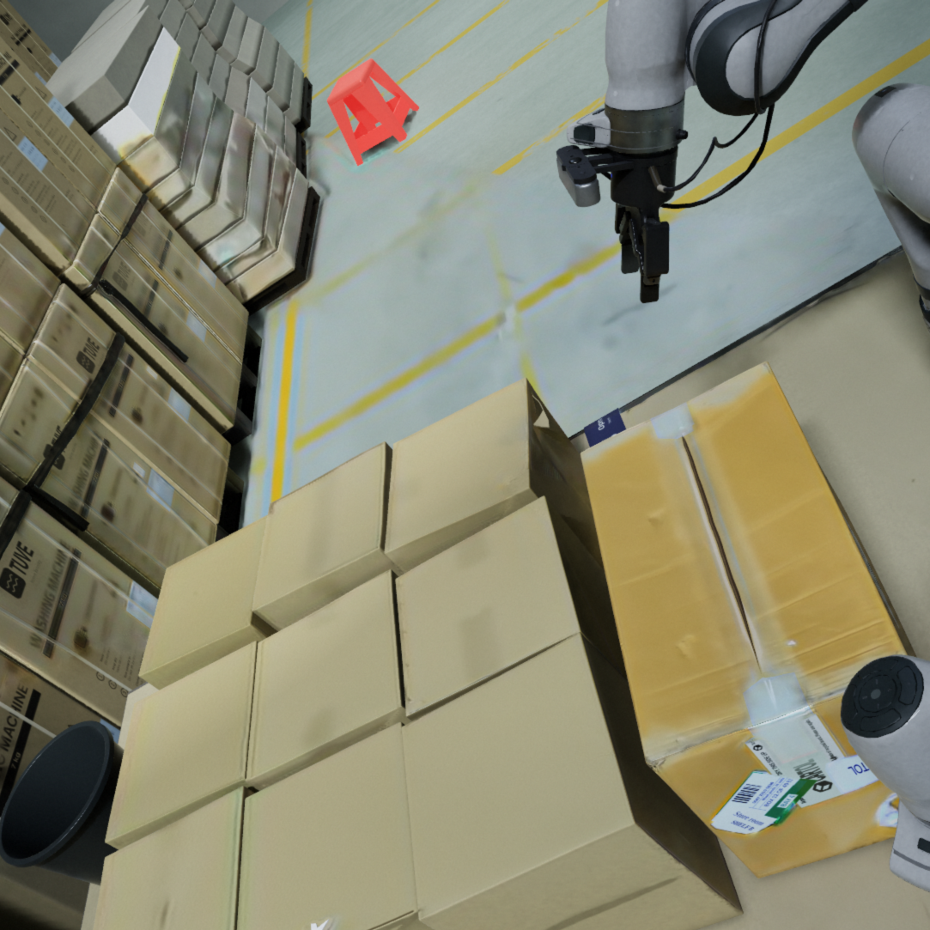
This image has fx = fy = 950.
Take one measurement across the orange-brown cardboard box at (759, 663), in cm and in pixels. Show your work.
Actual span ≈ 55.1 cm
Edges: (643, 421), (849, 851)
Span in pixels = √((849 − 643)² + (851 − 421)²) = 477 px
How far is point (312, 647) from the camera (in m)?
1.396
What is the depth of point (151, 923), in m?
1.225
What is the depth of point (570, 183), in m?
1.085
